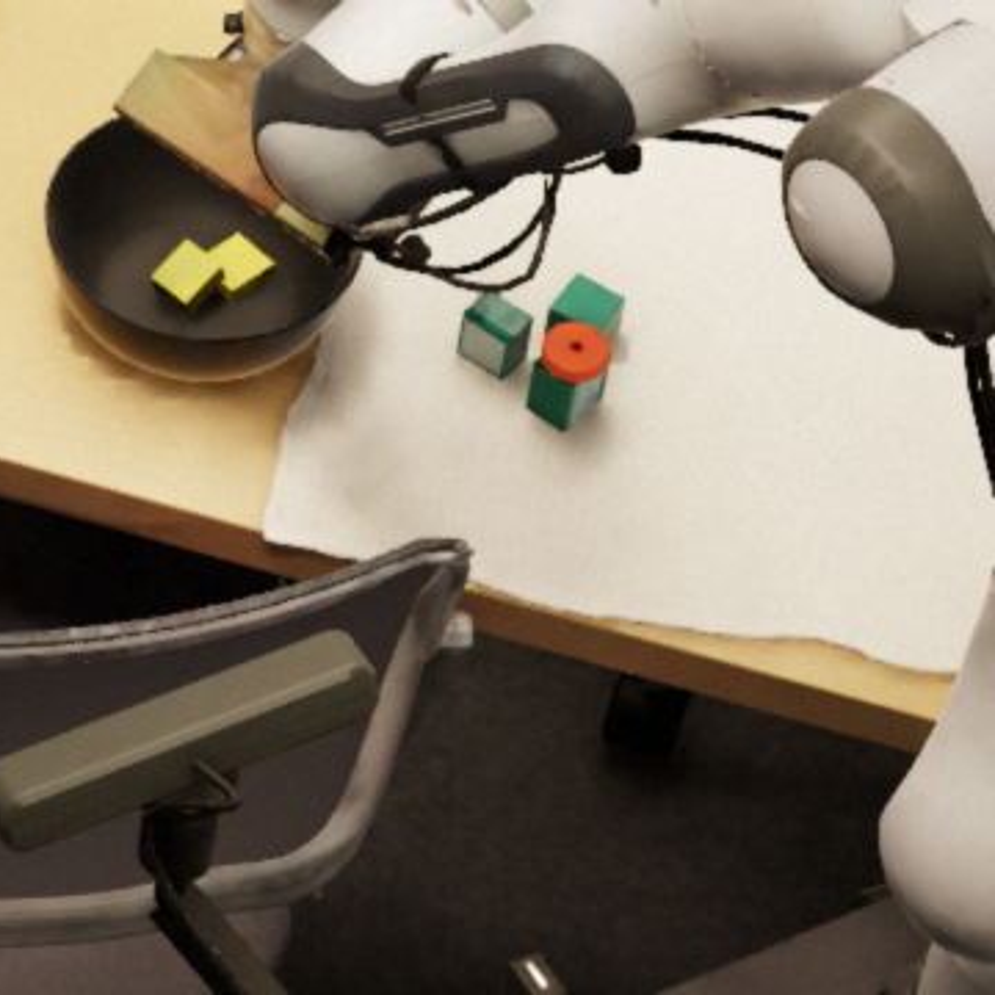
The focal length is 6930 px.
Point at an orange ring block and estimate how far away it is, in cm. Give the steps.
Position in the image: (584, 352)
Edge pixels: (541, 352), (610, 352)
Apparent span = 610 - 541 = 69 px
Real span ~ 3.7 cm
Distance from the camera = focal length * real span / apparent span = 6930 * 3.7 / 69 = 371.6 cm
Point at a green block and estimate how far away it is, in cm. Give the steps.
Position in the image: (567, 404)
Edge pixels: (527, 390), (596, 402)
Apparent span = sqrt((596 - 527)**2 + (402 - 390)**2) = 70 px
Real span ~ 3.9 cm
Distance from the camera = focal length * real span / apparent span = 6930 * 3.9 / 70 = 386.1 cm
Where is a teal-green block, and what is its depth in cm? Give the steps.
Position in the image: (501, 327)
Edge pixels: (475, 364), (513, 304)
Apparent span = sqrt((513 - 475)**2 + (364 - 304)**2) = 71 px
Real span ~ 3.9 cm
Distance from the camera = focal length * real span / apparent span = 6930 * 3.9 / 71 = 380.7 cm
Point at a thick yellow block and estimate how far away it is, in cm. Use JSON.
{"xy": [189, 272], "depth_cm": 371.0}
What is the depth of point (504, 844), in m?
4.778
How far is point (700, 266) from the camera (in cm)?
376.9
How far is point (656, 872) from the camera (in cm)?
477.3
